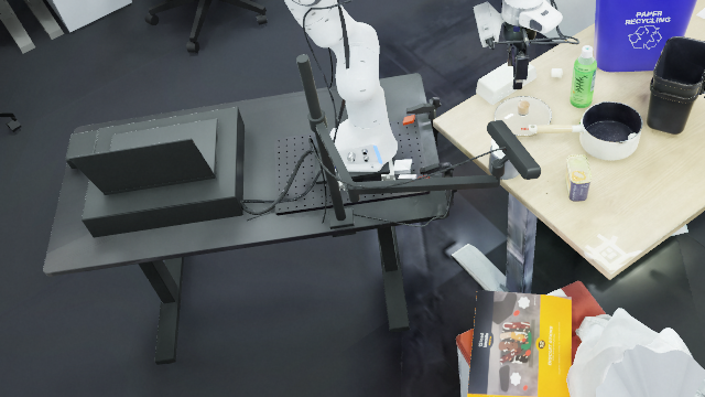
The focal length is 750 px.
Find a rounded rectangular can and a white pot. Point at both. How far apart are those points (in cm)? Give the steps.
Rounded rectangular can: at (581, 183), depth ~ 199.1 cm
White pot: at (600, 120), depth ~ 221.7 cm
Difference across the image ~ 22.9 cm
Depth difference = 221.7 - 199.1 = 22.6 cm
Total distance = sqrt(difference across the image**2 + depth difference**2) = sqrt(22.9**2 + 22.6**2) = 32.2 cm
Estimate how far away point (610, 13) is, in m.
2.165
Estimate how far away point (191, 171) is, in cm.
215.6
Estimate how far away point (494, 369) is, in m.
1.930
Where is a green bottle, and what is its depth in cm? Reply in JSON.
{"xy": [585, 88], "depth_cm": 220.1}
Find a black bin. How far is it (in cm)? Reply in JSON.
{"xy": [686, 81], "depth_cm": 218.5}
